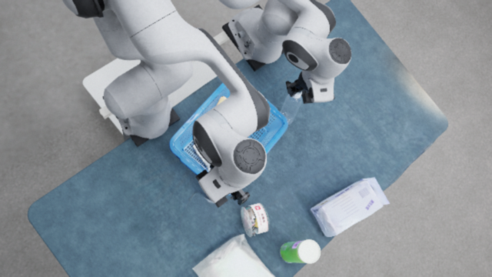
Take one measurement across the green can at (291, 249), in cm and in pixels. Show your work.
Physical size ≈ 6.3 cm
Opposite edges: (291, 241), (292, 262)
Size in the image = √((292 − 291)² + (262 − 241)²) = 21 px
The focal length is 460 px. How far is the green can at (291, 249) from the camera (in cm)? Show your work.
Depth = focal length × physical size ÷ size in the image = 460 × 6.3 ÷ 21 = 138.0 cm
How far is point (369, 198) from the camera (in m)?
1.560
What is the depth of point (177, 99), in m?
2.180
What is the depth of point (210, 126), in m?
0.952
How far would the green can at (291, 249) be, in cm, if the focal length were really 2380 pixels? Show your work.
Depth = focal length × physical size ÷ size in the image = 2380 × 6.3 ÷ 21 = 714.0 cm
